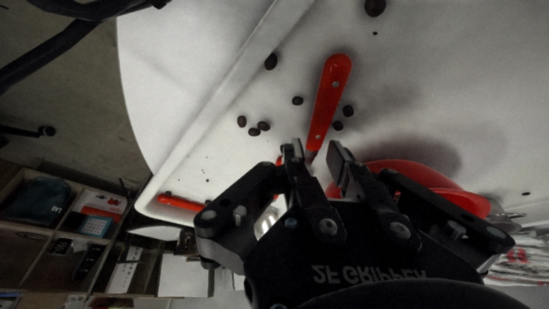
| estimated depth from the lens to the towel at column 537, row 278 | 13.9 in |
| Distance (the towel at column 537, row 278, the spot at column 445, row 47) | 20.1 in |
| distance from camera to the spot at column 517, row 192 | 10.3 in |
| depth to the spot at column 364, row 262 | 2.8 in |
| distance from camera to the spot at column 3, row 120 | 46.4 in |
